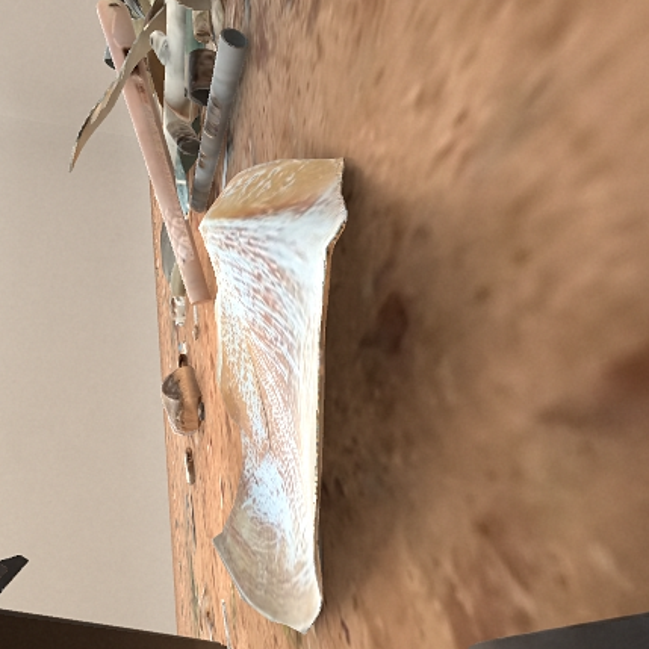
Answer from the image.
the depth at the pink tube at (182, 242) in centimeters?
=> 56.2
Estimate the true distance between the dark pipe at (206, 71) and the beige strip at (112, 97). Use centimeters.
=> 18.6
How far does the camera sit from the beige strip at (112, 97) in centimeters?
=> 50.0
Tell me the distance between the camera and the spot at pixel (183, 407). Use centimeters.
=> 72.4
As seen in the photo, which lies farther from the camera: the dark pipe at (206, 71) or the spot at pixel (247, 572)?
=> dark pipe at (206, 71)
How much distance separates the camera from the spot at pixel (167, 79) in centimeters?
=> 56.6
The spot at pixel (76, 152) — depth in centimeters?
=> 44.5
